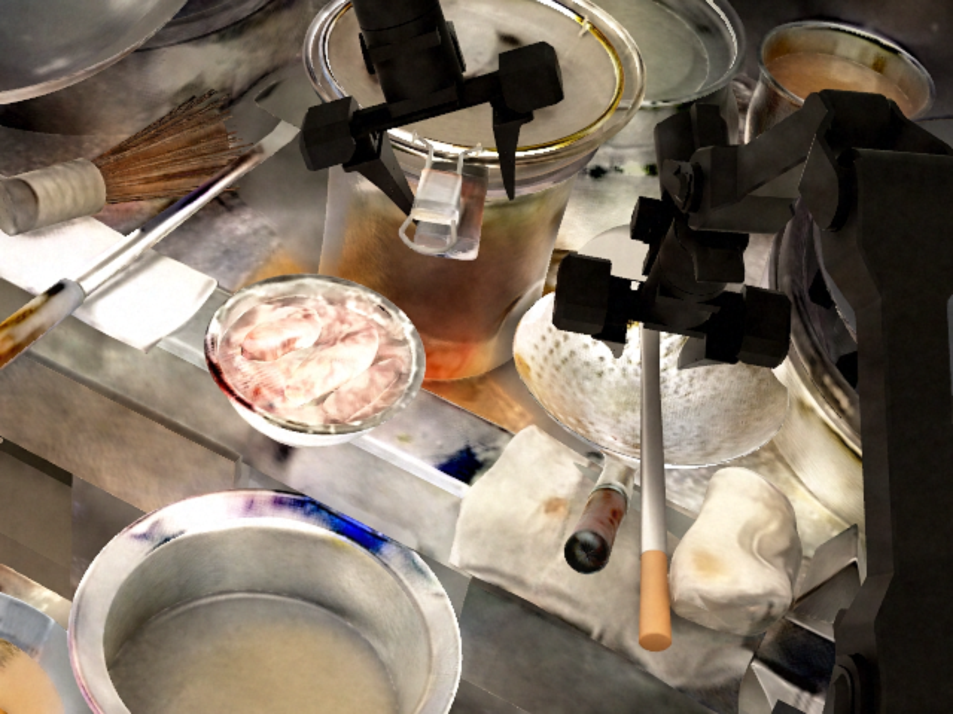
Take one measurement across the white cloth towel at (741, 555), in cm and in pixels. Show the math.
True span ≈ 8.6 cm
Endpoints: (688, 529), (796, 582)
Span in pixels = √((796 - 688)² + (582 - 529)²) = 120 px
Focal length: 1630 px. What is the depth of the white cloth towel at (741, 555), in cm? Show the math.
Distance from the camera = focal length · true span / span in pixels = 1630 · 8.6 / 120 = 116.8 cm
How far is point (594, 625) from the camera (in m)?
1.214
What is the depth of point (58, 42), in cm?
145.6
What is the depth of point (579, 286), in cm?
127.3
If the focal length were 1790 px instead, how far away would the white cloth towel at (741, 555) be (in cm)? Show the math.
Distance from the camera = focal length · true span / span in pixels = 1790 · 8.6 / 120 = 128.3 cm
